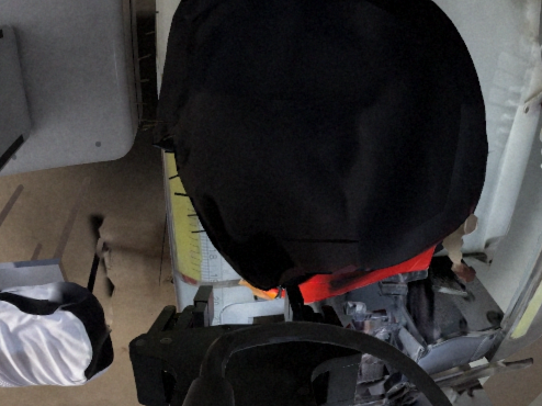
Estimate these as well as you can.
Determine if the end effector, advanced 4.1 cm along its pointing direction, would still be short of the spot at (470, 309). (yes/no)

yes

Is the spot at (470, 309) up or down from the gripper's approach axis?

down

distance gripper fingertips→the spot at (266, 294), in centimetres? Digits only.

8.1

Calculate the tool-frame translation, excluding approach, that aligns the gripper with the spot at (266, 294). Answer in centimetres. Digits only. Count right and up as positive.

(1.2, -2.7)

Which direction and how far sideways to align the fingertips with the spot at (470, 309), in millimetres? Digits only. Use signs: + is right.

189

